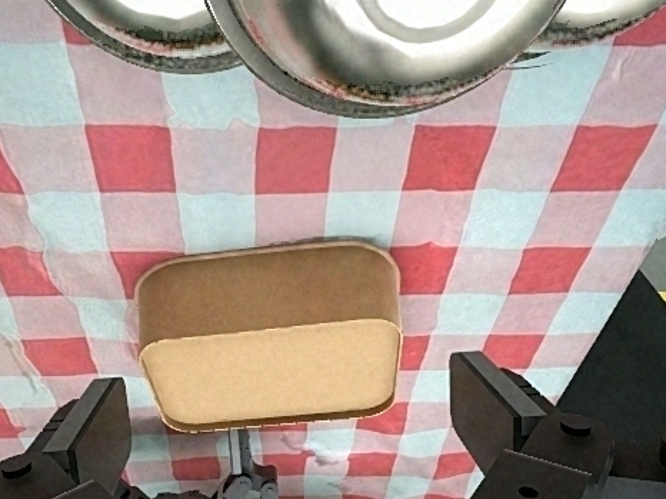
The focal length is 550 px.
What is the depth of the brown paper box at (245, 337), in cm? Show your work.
Physical span ≈ 14.0 cm
Opposite edges: (138, 346), (401, 324)
Span in pixels = √((401 − 138)² + (346 − 324)²) = 264 px
Distance from the camera = focal length × physical span ÷ span in pixels = 550 × 14.0 ÷ 264 = 29.2 cm
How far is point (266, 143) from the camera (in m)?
0.274
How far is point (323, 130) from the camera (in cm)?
27.1
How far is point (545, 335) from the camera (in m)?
0.381
